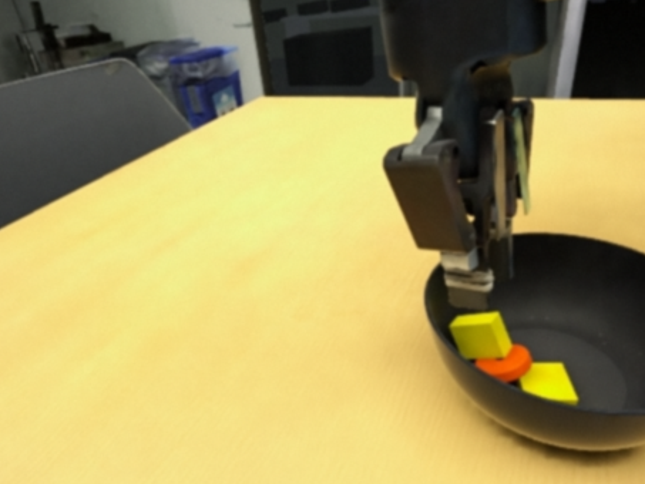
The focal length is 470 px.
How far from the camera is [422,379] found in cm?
33.5

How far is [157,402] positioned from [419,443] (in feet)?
0.620

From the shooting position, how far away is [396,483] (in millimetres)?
270

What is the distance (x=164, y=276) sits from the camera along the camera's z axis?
19.18 inches

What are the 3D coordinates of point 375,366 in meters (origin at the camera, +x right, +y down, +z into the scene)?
(0.040, 0.094, 0.350)

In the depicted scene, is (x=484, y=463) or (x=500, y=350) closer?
(x=484, y=463)

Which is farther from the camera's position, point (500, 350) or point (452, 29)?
point (500, 350)

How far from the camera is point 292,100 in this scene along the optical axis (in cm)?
108.7

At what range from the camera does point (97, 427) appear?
1.070 feet

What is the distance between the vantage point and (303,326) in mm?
397

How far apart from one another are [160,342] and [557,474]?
1.008 ft

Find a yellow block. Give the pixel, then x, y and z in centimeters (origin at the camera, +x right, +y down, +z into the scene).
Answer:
(469, 333), at (10.2, 6.4, 32.4)

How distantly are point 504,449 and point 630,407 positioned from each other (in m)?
0.086

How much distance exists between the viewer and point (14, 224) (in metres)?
0.642

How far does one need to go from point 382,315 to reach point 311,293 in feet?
0.240

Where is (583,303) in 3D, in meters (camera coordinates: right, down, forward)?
(0.201, 0.048, 0.360)

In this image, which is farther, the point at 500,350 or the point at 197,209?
the point at 197,209

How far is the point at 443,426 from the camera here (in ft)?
0.983
